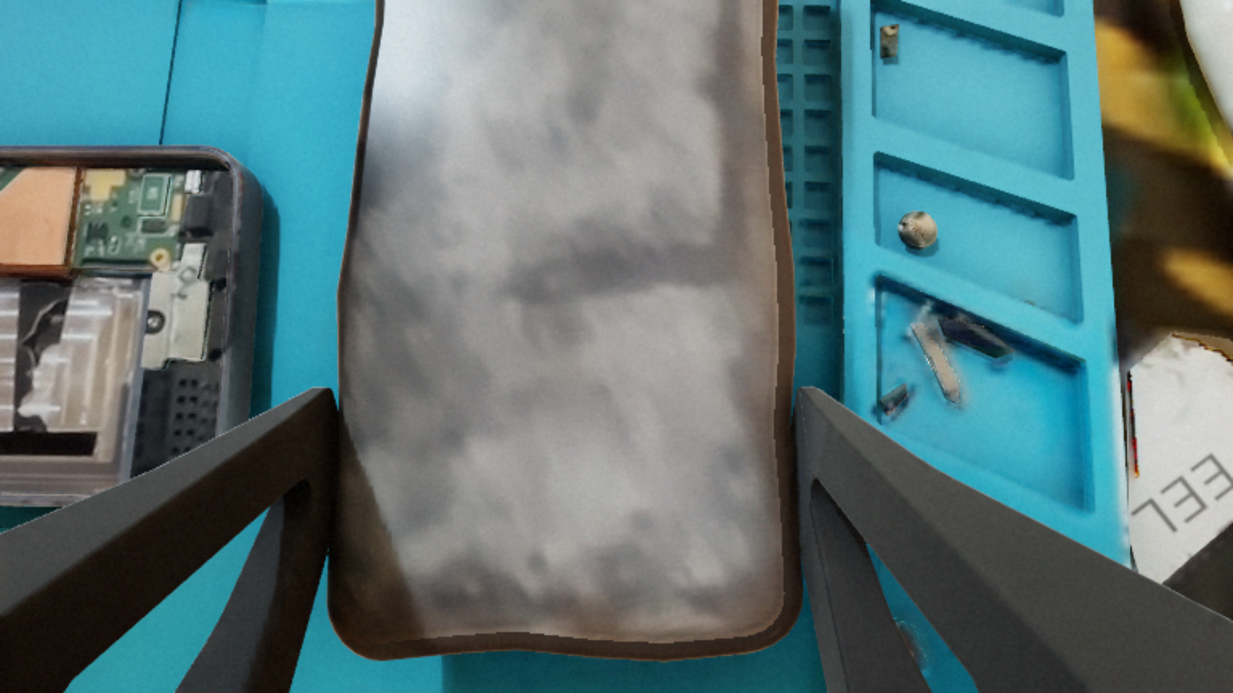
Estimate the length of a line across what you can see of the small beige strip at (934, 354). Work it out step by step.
Physical size: about 1.7 cm
Edge pixels: (918, 322), (958, 402)
Size in pixels = sqrt((958 - 918)^2 + (402 - 322)^2) = 89 px
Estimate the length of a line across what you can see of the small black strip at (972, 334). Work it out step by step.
Physical size: about 1.5 cm
Edge pixels: (937, 319), (1012, 352)
Size in pixels = sqrt((1012 - 937)^2 + (352 - 319)^2) = 82 px
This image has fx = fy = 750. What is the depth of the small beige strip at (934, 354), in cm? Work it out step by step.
Distance from the camera = focal length * physical size / size in pixels = 750 * 1.7 / 89 = 14.3 cm
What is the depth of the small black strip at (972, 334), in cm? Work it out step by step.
Distance from the camera = focal length * physical size / size in pixels = 750 * 1.5 / 82 = 13.7 cm
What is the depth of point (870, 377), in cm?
14.5
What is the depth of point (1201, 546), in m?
0.14
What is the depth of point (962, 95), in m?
0.16
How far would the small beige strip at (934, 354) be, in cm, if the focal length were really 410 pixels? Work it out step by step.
Distance from the camera = focal length * physical size / size in pixels = 410 * 1.7 / 89 = 7.8 cm
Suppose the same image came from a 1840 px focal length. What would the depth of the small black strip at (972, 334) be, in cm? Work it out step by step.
Distance from the camera = focal length * physical size / size in pixels = 1840 * 1.5 / 82 = 33.7 cm
